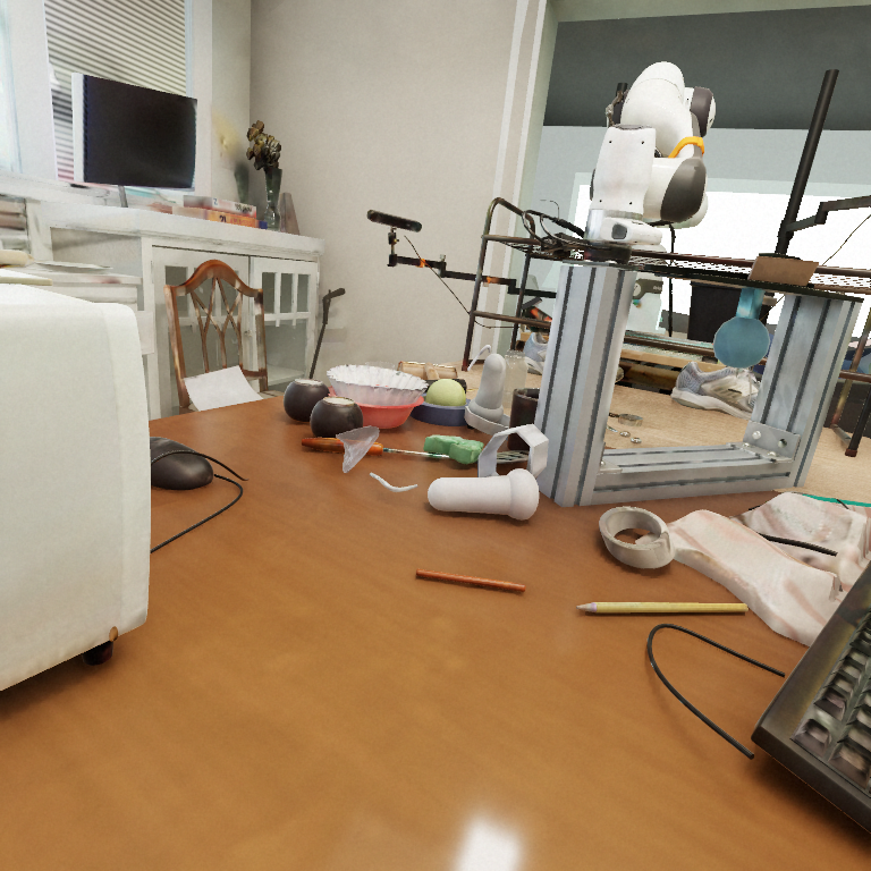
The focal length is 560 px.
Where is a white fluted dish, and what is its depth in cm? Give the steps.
Position in the image: (341, 378)
Endpoints: (328, 379), (422, 392)
Size in the image = √((422 - 328)² + (392 - 379)²) = 95 px
Real size ≈ 13.8 cm
Distance from the camera = focal length × real size / size in the image = 560 × 13.8 / 95 = 81.3 cm
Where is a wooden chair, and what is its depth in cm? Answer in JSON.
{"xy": [196, 278], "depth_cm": 193.4}
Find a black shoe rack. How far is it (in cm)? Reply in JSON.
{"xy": [531, 248], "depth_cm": 136.9}
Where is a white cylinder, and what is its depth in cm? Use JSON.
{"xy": [472, 491], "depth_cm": 56.6}
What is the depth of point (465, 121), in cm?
239.2
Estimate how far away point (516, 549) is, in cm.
51.7
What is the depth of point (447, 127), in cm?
242.6
